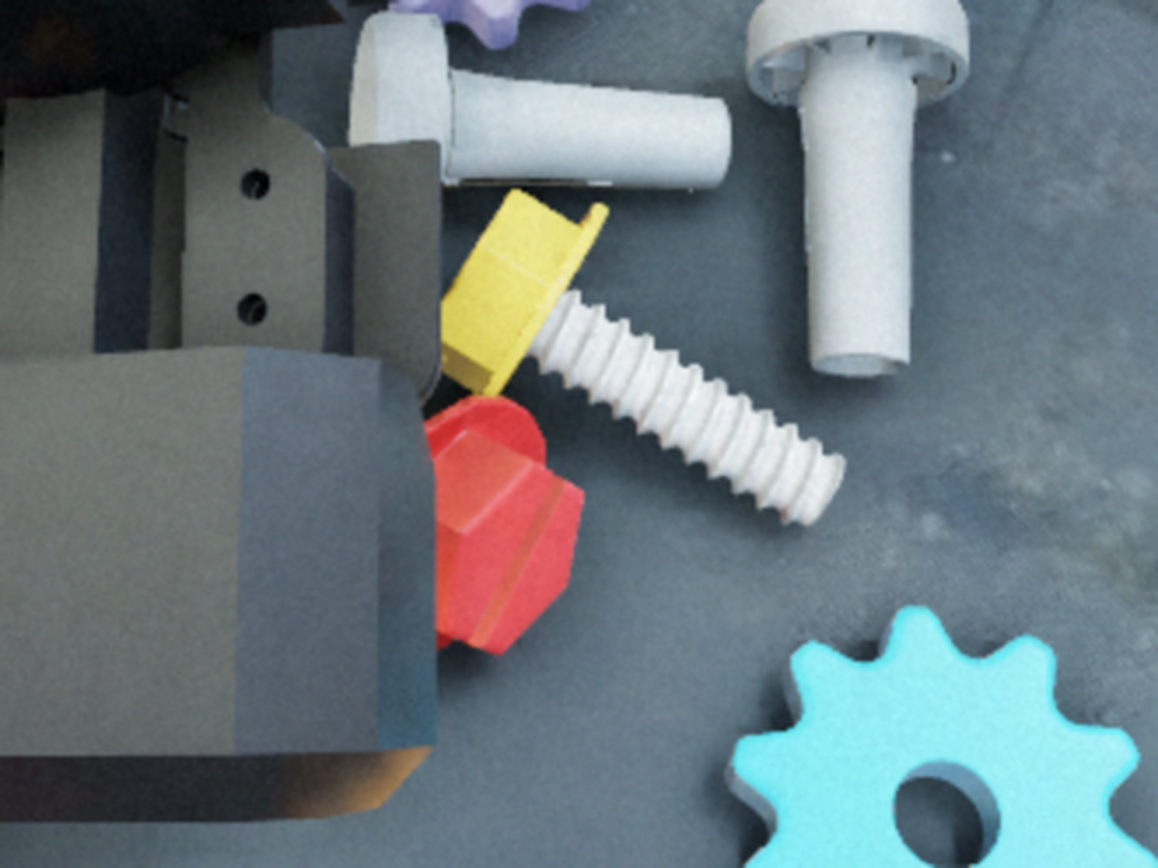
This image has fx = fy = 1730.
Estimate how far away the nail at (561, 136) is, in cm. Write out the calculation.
True size ≈ 5.8 cm
Edges: (354, 75), (720, 184)
Size in pixels = sqrt((720 - 354)^2 + (184 - 75)^2) = 382 px
Depth = focal length * true size / size in pixels = 1730 * 5.8 / 382 = 26.3 cm
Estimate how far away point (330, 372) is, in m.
0.149
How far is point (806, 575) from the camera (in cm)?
24.3
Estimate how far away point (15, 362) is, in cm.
15.0
